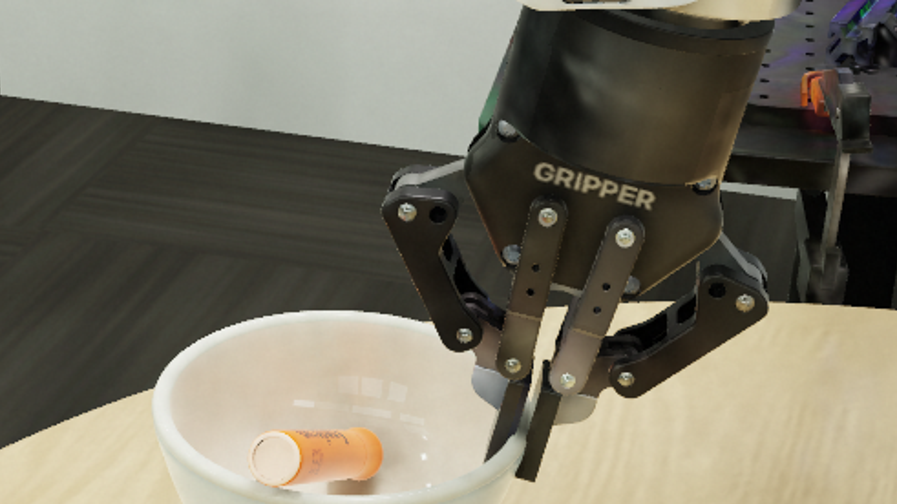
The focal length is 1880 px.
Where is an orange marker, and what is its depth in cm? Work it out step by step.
Pixel: (289, 450)
Opposite edges: (304, 429), (308, 483)
Size in pixels = sqrt((308 - 304)^2 + (483 - 429)^2) = 54 px
Physical size: about 1.8 cm
Depth = focal length * physical size / size in pixels = 1880 * 1.8 / 54 = 62.7 cm
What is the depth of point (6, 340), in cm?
240.9
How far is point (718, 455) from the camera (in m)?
0.815
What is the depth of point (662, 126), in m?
0.553
